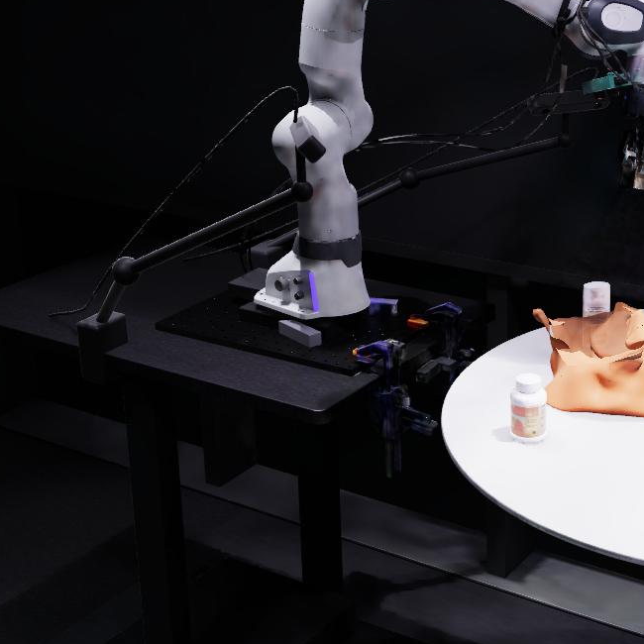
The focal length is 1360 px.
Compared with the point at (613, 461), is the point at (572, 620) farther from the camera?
yes
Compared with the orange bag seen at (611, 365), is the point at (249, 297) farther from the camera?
yes
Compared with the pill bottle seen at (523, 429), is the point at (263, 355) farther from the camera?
yes
